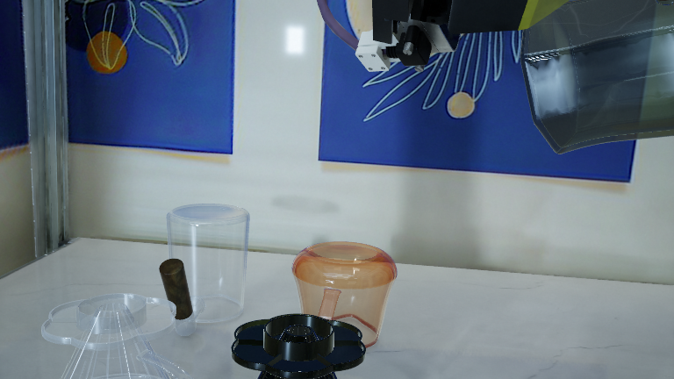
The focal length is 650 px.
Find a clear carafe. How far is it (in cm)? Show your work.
Location: (204, 266)
Edge pixels: (198, 322), (207, 203)
Size in pixels = √((207 − 198)² + (322 − 203)²) = 119 px
Actual size ≈ 12.8 cm
Distance = focal length × actual size / size in pixels = 650 × 12.8 / 119 = 69.9 cm
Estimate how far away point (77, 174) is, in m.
0.98
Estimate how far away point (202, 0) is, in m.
0.90
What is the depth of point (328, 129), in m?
0.91
